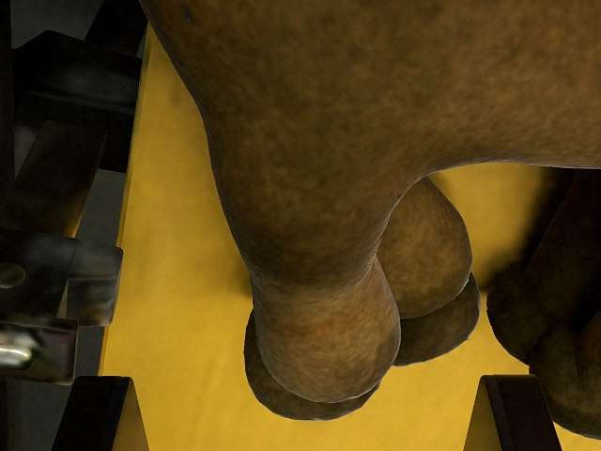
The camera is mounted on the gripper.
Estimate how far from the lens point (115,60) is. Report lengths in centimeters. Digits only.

20.7

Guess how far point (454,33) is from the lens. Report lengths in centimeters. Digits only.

8.2

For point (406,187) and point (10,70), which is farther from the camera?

point (10,70)

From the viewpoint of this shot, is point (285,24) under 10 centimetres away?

yes

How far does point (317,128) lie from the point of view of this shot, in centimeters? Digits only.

9.0

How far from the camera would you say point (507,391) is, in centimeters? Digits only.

8.6

